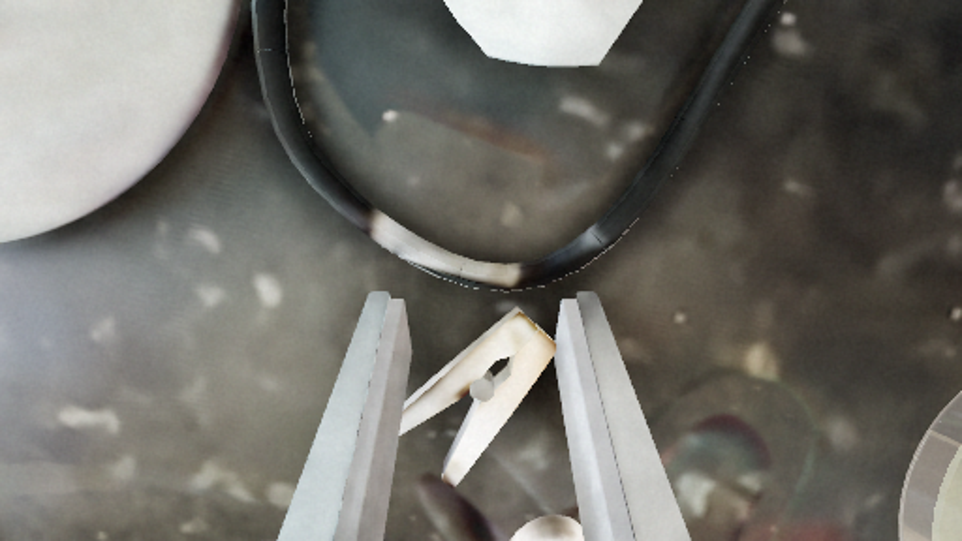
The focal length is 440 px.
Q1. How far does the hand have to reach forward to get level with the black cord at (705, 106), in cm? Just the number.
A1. 3.6

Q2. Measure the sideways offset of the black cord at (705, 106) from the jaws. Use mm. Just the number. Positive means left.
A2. -52

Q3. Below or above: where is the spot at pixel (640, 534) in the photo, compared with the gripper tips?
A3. below

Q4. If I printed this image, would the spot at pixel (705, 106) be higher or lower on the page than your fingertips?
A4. higher

